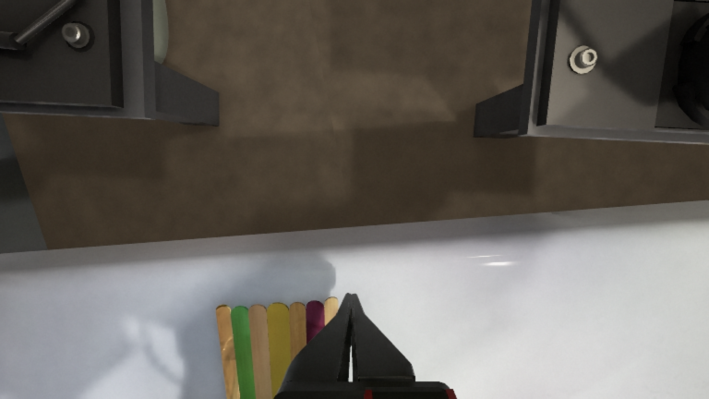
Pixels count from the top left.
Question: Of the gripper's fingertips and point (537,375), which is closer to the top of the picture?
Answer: the gripper's fingertips

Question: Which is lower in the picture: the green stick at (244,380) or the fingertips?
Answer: the green stick at (244,380)

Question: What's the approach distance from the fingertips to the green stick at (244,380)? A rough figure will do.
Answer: approximately 2cm

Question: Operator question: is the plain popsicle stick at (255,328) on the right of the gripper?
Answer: no

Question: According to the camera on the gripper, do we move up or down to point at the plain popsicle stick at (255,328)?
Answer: down

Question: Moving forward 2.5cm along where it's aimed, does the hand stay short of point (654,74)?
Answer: no

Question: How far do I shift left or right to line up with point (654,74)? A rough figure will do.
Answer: right by 17cm

